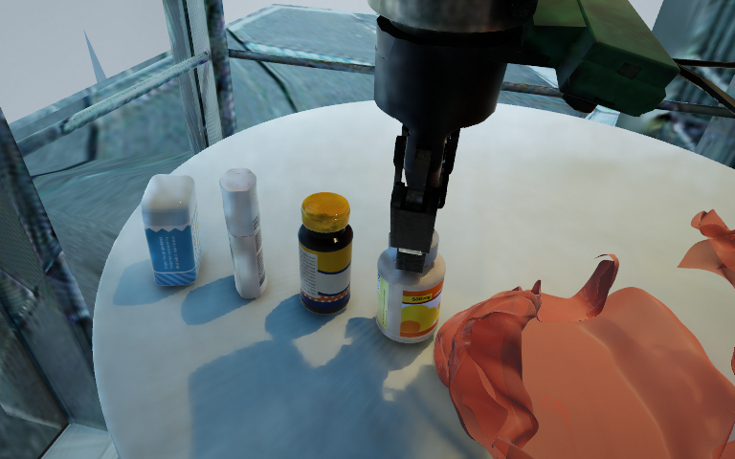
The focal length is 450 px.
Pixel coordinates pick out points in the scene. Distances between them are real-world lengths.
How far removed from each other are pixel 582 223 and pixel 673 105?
3.742 ft

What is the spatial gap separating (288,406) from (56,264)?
93.7 centimetres

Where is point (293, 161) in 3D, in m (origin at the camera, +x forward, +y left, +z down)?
(0.666, 0.109, -0.101)

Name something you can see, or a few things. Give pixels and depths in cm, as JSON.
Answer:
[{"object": "brown bottle", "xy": [319, 295], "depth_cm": 39.9}]

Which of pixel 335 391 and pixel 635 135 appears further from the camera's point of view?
pixel 635 135

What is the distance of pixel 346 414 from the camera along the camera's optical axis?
0.34 m

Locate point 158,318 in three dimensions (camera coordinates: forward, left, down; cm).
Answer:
(40.2, 18.6, 8.0)

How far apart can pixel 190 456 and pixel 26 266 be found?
36.89 inches

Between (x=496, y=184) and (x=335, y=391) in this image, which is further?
(x=496, y=184)

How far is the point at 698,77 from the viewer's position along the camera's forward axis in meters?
0.21

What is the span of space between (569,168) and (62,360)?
130.4 centimetres

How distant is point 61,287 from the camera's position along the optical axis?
1.04 meters

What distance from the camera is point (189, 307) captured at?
416 mm

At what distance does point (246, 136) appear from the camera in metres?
0.73

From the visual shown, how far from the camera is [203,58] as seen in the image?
5.010 feet

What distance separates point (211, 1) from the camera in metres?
1.44

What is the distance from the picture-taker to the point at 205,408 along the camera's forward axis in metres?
0.33

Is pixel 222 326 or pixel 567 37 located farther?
pixel 222 326
